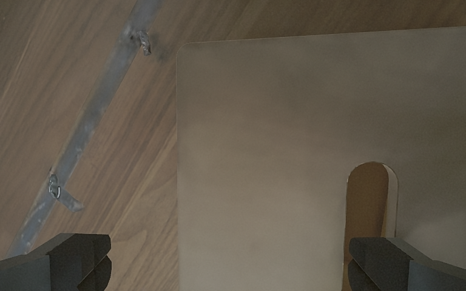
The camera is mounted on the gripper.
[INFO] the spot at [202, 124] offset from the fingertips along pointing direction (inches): 0.9
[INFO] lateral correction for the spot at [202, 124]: left
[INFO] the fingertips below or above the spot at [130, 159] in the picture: below
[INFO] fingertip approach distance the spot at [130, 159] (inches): 6.1
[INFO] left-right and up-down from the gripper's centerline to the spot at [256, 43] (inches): right: 0.4 / up: 2.9
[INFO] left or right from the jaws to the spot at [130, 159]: left
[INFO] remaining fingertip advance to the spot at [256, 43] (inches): 0.7
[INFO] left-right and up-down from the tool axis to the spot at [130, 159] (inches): left: 3.6 / up: 0.4
